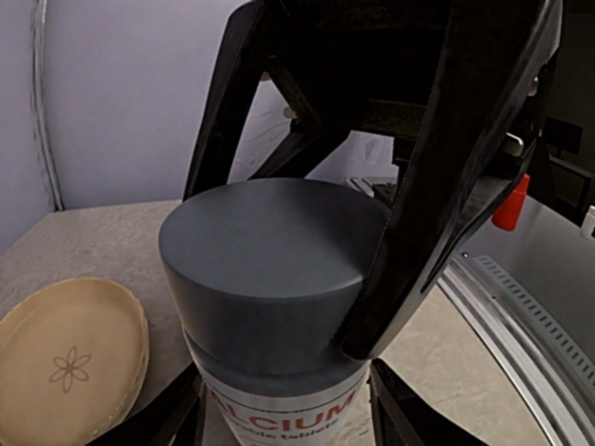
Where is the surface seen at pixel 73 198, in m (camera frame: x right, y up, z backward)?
(-0.579, 0.064, -0.516)

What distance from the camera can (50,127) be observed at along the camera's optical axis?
42.2cm

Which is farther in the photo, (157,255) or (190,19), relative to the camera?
(190,19)

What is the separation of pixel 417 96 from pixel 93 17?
69.1 cm

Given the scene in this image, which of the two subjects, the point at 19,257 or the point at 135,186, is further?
the point at 135,186

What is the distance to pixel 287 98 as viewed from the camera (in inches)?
3.49

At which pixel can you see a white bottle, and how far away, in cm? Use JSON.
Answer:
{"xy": [588, 225], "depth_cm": 34.9}

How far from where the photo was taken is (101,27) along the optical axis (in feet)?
1.16

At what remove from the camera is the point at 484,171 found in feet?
0.20

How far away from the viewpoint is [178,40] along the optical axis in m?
0.41

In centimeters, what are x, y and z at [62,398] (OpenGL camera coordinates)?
(-19.0, -14.1, -12.0)

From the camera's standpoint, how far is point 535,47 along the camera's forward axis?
0.071ft

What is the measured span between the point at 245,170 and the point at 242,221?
0.54 metres

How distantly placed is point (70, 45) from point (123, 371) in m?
0.68

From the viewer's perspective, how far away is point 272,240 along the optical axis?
4.3 cm

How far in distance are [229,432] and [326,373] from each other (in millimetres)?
154

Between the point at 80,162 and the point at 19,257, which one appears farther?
the point at 80,162

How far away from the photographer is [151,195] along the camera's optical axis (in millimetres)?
557

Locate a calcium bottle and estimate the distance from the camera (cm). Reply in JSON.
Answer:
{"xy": [230, 267], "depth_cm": 3.6}
